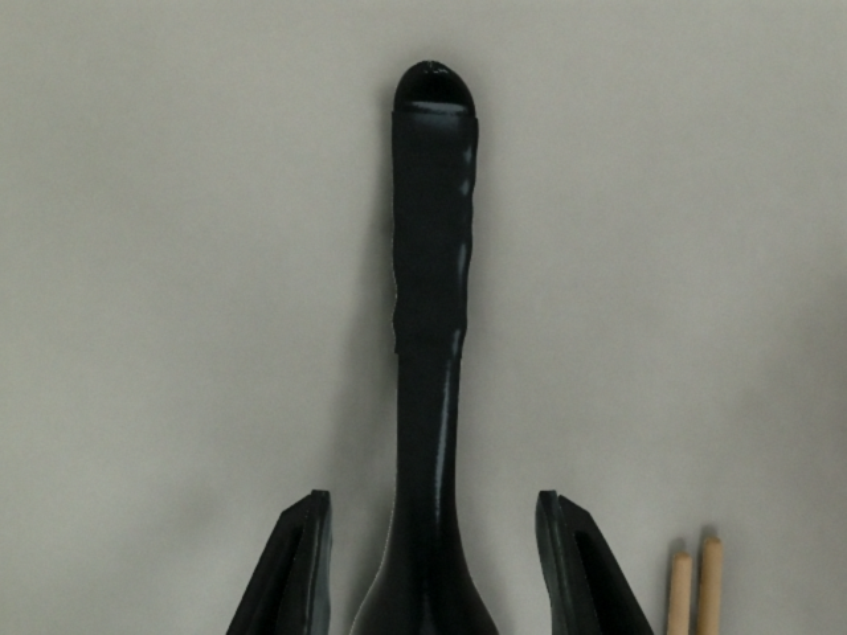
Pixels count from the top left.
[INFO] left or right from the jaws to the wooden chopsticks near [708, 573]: right
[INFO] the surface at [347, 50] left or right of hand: left
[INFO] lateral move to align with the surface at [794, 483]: right 3 in
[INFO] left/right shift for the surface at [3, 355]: left 4 in
